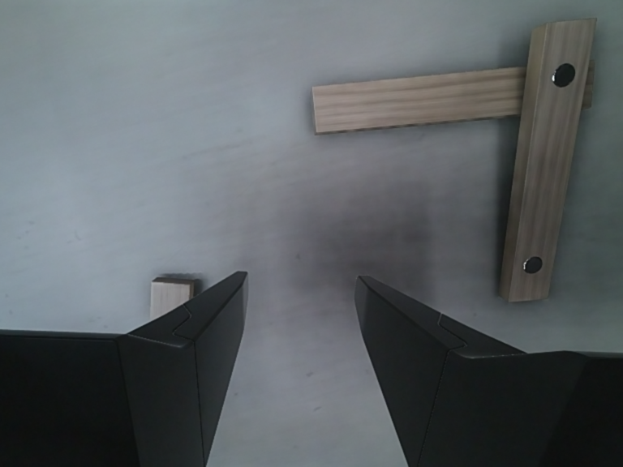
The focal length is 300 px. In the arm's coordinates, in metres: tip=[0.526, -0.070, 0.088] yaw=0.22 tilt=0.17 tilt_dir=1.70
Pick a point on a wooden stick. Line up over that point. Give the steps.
Wooden stick: pixel (549, 47)
Spot straight below the gripper: (296, 266)
Gap right in the picture: about 0.086 m
Gap up in the picture: about 0.087 m
Picture right, in the arm's axes = (cos(yaw), sin(yaw)) = (cos(0.22), sin(0.22)) = (0.976, 0.218)
Picture up, in the arm's axes = (-sin(yaw), cos(yaw)) = (-0.218, 0.976)
Move = gap right * picture right + gap up * picture up = 0.086 * (0.976, 0.218) + 0.087 * (-0.218, 0.976) = (0.065, 0.104) m
Target = tip + move = (0.526, -0.070) + (0.065, 0.104) = (0.591, 0.034) m
Distance to move = sqrt(0.065^2 + 0.104^2) = 0.123 m
Lined up before the move (within 0.02 m)? 0.123 >= 0.02, so no
